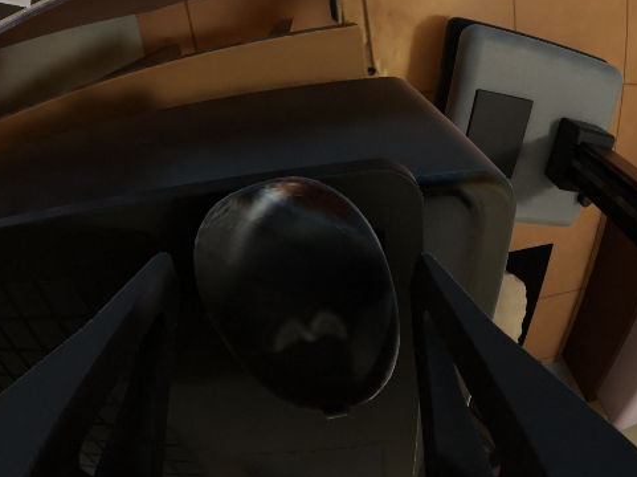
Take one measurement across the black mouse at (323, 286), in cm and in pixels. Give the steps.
Real size: about 4.6 cm
Edges: (221, 338), (385, 256)
Size in pixels = sqrt((385 - 221)^2 + (338 - 256)^2) = 183 px
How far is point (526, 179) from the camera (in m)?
0.91
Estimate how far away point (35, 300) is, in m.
0.13
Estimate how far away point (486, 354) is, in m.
0.07
